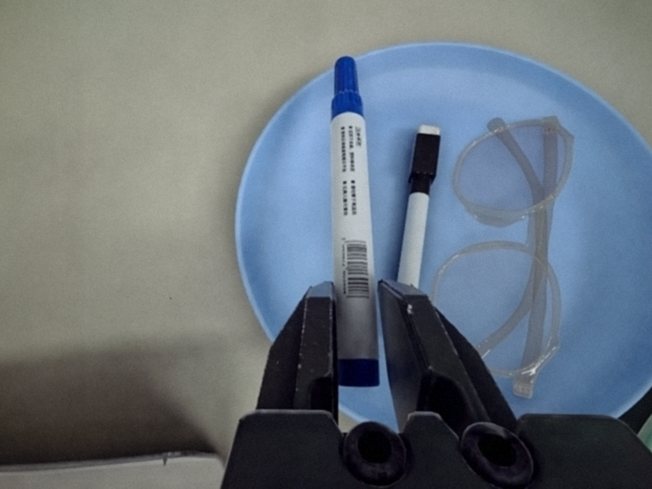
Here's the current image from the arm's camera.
Query: The white marker seen at 361,373 — depth?
Result: Roughly 9.3 centimetres.
Query: The clear glasses seen at 513,342 — depth?
Result: Roughly 13.1 centimetres.
Query: The point at 254,250 — depth?
Result: Roughly 15.0 centimetres.
Query: The point at 546,374 — depth?
Result: Roughly 14.2 centimetres.
Query: The point at 245,387 — depth?
Result: Roughly 14.9 centimetres.
Query: The point at 398,160 — depth?
Result: Roughly 17.9 centimetres.
Query: Check if the point at 65,331 is closer to camera than the point at 579,397. (Y/N)
Result: N
Query: Depth to the point at 7,198, please.
Result: Estimated at 18.0 centimetres.
